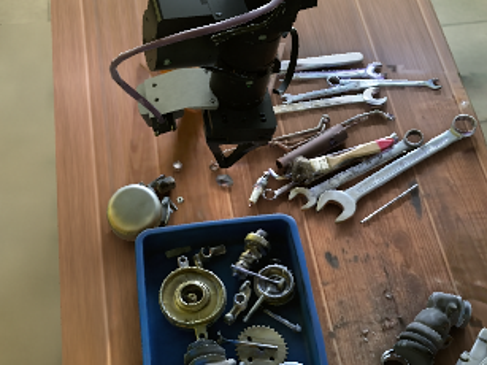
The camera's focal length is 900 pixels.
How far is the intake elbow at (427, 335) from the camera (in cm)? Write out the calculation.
True span ≈ 4.2 cm
Edge pixels: (412, 323), (444, 348)
Span in pixels = sqrt((444 - 412)^2 + (348 - 323)^2) = 41 px
Depth = focal length * true span / span in pixels = 900 * 4.2 / 41 = 92.2 cm
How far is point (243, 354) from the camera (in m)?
0.978
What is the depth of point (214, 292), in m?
1.007
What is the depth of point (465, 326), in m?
0.972
